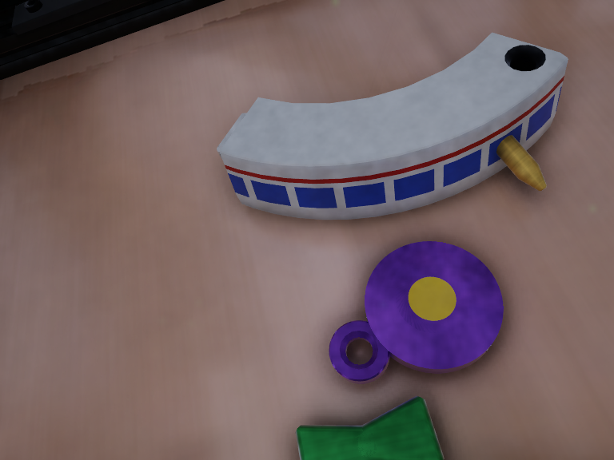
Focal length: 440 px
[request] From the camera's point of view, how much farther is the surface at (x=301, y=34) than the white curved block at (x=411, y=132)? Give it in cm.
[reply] 7.5cm
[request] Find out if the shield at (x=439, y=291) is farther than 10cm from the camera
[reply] Yes
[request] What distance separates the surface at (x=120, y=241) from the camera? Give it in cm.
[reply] 16.7cm
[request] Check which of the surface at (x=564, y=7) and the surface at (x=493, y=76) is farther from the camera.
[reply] The surface at (x=564, y=7)
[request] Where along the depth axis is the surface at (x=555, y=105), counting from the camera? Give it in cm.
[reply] 14.4cm
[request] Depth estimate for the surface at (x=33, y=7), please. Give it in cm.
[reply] 21.4cm
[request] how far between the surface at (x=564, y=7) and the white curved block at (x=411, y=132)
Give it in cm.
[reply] 11.1cm
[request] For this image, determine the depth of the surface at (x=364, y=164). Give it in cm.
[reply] 12.9cm
